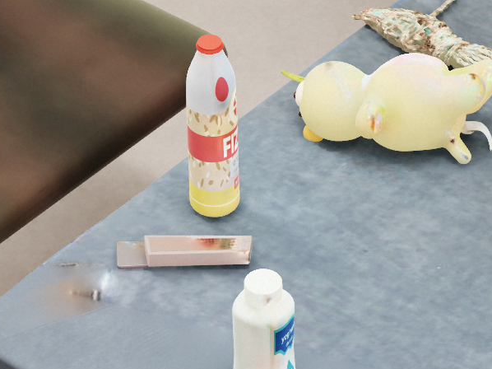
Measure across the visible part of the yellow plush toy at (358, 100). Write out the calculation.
Real size ≈ 21.0 cm
Opposite edges: (293, 95), (475, 111)
Size in pixels = √((475 - 293)² + (111 - 95)²) = 183 px
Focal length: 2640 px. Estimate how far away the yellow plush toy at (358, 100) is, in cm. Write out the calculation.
Depth = focal length × real size / size in pixels = 2640 × 21.0 / 183 = 303.0 cm
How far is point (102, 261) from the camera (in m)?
2.92
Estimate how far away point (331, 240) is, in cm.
293.9
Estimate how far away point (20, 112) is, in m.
3.73
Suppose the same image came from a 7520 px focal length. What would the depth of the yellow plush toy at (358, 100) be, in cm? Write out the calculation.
Depth = focal length × real size / size in pixels = 7520 × 21.0 / 183 = 863.0 cm
